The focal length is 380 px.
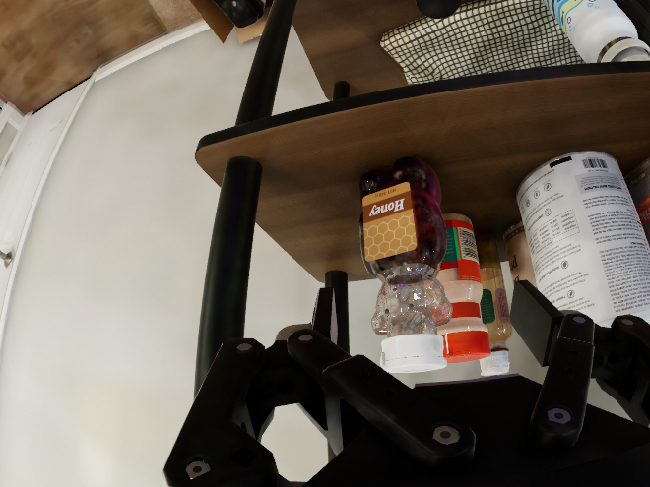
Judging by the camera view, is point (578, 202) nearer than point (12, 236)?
Yes

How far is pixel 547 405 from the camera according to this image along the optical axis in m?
0.067

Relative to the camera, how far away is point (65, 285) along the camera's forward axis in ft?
2.863

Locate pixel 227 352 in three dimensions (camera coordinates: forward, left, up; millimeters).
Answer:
(107, 29, -32)

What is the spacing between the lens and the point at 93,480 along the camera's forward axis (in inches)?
24.46

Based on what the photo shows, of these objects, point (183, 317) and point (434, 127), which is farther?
point (183, 317)

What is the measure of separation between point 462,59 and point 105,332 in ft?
2.977

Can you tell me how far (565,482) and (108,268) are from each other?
975 mm

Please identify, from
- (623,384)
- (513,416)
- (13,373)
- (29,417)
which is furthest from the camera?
(13,373)

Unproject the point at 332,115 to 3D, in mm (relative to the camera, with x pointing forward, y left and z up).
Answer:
(233, -4, 81)

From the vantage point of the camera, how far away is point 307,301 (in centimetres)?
62.5

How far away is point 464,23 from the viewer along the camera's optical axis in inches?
18.66

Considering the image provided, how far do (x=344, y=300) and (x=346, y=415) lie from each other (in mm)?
359

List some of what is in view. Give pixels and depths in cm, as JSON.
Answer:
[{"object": "honey bottle", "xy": [404, 199], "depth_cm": 25.0}, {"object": "white round canister", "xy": [612, 244], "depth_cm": 20.6}, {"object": "white water bottle", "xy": [606, 23], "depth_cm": 26.0}]

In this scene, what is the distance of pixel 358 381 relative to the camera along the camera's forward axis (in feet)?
0.281

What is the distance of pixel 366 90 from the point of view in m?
0.632

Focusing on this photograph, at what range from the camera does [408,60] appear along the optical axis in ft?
1.802

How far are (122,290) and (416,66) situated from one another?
2.501 ft
